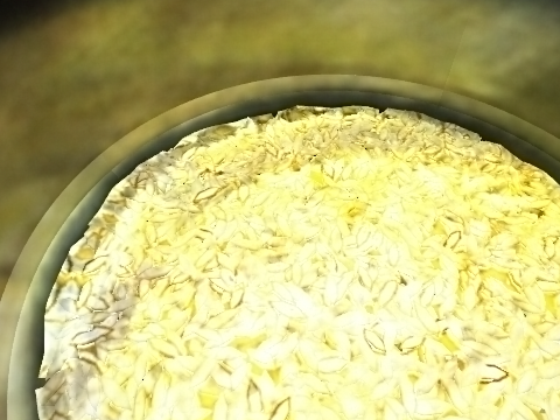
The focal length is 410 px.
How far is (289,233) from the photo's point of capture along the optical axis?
111 millimetres

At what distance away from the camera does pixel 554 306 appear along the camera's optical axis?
3.78 inches

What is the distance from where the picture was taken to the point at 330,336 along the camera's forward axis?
0.091m

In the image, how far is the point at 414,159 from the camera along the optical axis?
130mm

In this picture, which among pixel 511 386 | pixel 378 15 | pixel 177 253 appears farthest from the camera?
pixel 378 15

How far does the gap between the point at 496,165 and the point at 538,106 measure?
0.068ft

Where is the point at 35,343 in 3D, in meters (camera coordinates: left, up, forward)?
(0.051, -0.028, 0.089)

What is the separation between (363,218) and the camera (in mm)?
114

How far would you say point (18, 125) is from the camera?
0.294ft

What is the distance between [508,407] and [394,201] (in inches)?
2.28

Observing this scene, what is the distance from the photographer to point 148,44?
0.113 metres

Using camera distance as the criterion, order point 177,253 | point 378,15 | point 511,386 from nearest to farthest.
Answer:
point 511,386 → point 177,253 → point 378,15

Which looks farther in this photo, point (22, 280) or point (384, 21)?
point (384, 21)

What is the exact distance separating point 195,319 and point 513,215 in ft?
0.299

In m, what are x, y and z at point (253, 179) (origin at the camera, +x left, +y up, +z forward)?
(0.008, 0.009, 0.125)

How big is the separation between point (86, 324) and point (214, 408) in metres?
0.035

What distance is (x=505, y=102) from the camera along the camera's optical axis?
129mm

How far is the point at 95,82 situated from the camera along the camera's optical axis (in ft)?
0.346

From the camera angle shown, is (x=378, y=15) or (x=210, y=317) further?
(x=378, y=15)

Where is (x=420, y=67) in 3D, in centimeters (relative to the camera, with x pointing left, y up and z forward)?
(-4.8, 4.8, 13.6)

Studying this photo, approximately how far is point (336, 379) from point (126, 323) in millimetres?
48

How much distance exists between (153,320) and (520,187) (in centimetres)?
11.1

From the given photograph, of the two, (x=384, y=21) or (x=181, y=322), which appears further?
(x=384, y=21)
